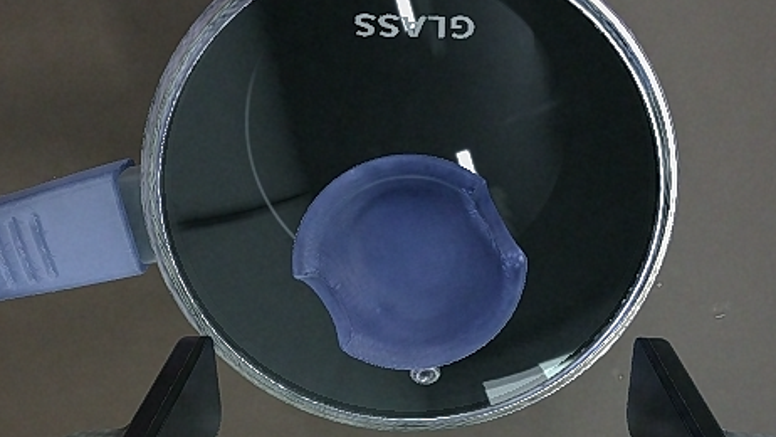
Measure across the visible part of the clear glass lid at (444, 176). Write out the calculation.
Physical span: about 16.9 cm
Edges: (141, 176), (680, 176)
Apparent span = 680 - 141 = 539 px
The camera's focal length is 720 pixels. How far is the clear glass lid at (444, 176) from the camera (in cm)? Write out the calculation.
Distance = focal length * physical span / apparent span = 720 * 16.9 / 539 = 22.6 cm
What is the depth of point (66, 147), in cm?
31.7
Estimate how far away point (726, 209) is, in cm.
32.6
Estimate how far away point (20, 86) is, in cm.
30.8
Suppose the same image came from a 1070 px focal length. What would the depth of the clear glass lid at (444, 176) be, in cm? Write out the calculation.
Distance = focal length * physical span / apparent span = 1070 * 16.9 / 539 = 33.5 cm
